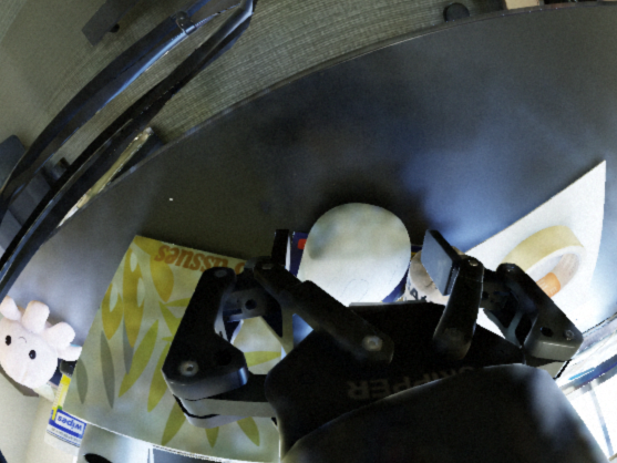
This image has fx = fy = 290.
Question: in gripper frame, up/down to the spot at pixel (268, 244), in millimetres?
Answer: 11 mm down

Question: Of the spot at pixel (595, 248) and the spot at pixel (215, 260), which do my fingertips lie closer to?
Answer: The spot at pixel (215, 260)

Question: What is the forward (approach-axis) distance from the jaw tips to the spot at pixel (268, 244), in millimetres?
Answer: 14 mm

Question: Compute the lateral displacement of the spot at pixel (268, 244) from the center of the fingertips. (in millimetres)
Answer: 55 mm left

